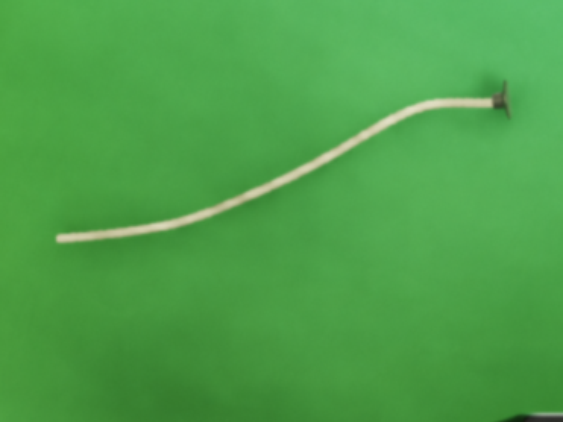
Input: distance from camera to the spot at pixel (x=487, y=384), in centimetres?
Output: 25
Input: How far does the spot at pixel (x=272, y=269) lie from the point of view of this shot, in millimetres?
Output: 249
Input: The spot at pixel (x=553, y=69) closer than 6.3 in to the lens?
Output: no
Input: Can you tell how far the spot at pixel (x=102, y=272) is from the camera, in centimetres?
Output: 25
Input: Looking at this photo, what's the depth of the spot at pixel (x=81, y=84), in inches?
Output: 10
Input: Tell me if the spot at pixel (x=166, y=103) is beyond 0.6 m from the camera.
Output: no
